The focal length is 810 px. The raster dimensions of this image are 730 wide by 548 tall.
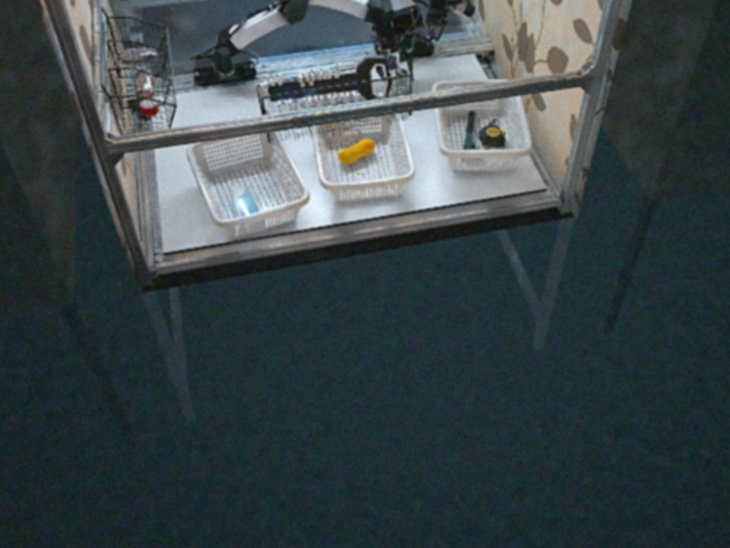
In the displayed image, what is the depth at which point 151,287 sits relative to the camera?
2214 millimetres

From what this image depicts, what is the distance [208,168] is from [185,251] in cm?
29.4

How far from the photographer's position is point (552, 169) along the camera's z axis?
246.4cm

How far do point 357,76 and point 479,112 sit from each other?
65.7 cm

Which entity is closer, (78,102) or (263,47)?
(78,102)

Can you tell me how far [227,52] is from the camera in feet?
8.442

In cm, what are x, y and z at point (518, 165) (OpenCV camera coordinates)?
(45.6, -32.2, 239.2)

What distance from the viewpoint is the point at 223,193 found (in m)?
2.323

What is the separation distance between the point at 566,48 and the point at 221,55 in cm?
107.7

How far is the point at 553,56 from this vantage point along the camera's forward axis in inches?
90.16

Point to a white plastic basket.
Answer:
(272,219)

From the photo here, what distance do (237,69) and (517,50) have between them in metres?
0.909

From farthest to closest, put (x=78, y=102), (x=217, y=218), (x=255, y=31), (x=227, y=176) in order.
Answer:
1. (x=255, y=31)
2. (x=227, y=176)
3. (x=217, y=218)
4. (x=78, y=102)

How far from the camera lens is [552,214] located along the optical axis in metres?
2.365

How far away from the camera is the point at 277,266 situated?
2254 mm

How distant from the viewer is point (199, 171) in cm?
228.3

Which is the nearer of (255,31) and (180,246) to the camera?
(180,246)

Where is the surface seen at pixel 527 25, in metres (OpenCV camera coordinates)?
(0.495, -0.758, 2.440)
